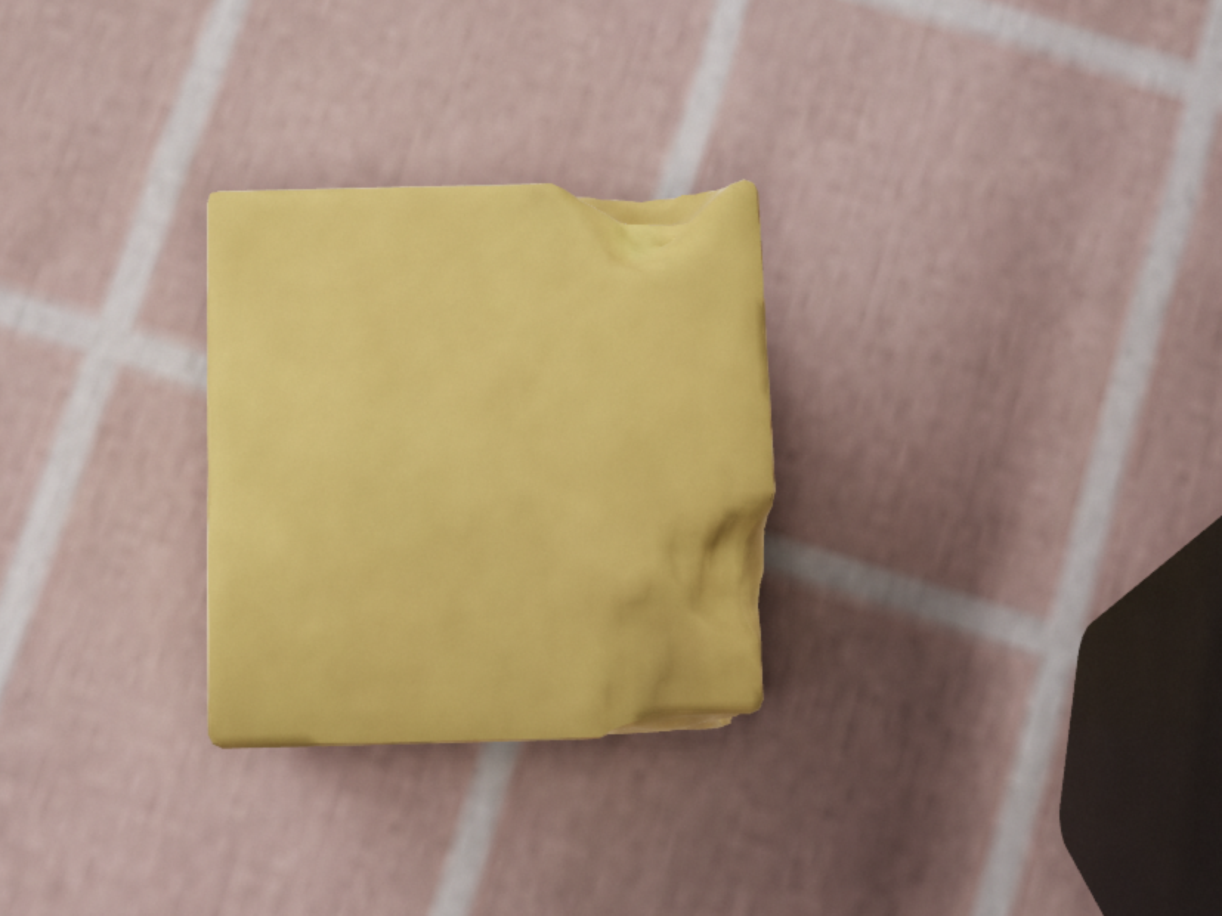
The yellow cube seen at [532, 556] is roughly 3.3 centimeters across.
The yellow cube seen at [532, 556] is at a depth of 10.5 centimeters.
